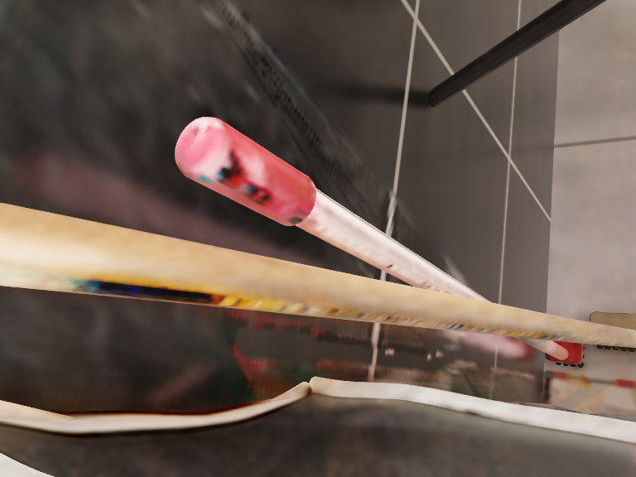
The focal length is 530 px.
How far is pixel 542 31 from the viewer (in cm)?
41.3

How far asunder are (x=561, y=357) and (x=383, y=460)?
0.77m

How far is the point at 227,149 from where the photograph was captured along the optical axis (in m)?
0.20

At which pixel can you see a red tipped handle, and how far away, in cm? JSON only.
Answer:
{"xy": [213, 157], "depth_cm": 19.6}

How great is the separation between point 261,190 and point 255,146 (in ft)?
0.06

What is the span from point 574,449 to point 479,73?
37.0 centimetres

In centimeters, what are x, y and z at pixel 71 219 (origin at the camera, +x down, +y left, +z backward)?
(-0.6, 7.4, -15.8)

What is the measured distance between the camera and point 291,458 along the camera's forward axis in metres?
0.21

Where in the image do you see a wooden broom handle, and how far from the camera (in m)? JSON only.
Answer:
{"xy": [323, 292], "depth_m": 0.233}

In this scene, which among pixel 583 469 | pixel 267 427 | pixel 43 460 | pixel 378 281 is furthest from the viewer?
pixel 378 281

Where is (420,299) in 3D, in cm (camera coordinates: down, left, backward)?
(3.4, -5.7, -29.3)

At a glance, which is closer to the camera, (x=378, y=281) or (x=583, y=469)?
(x=583, y=469)

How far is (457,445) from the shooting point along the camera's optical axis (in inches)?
7.67

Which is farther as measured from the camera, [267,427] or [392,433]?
[267,427]

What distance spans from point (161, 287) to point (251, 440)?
0.285ft

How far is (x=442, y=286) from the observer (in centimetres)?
40.1

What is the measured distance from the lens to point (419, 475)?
0.17 m

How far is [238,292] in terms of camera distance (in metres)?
0.20

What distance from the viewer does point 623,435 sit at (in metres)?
0.21
